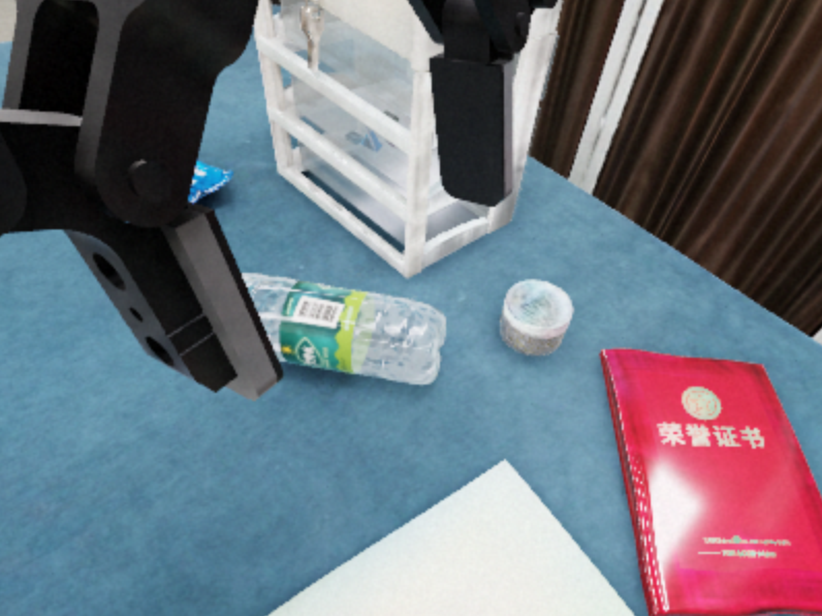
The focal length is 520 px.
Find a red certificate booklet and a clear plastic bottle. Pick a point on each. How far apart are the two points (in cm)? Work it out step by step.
Red certificate booklet: at (690, 503), depth ≈ 38.1 cm
Clear plastic bottle: at (383, 323), depth ≈ 38.0 cm
Gap across the image ≈ 26.2 cm
Depth gap = 38.1 - 38.0 = 0.1 cm
Total distance = √(gap across the image² + depth gap²) = √(26.2² + 0.1²) = 26.2 cm
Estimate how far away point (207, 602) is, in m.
0.309
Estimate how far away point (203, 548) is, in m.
0.326
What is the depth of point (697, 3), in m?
0.677
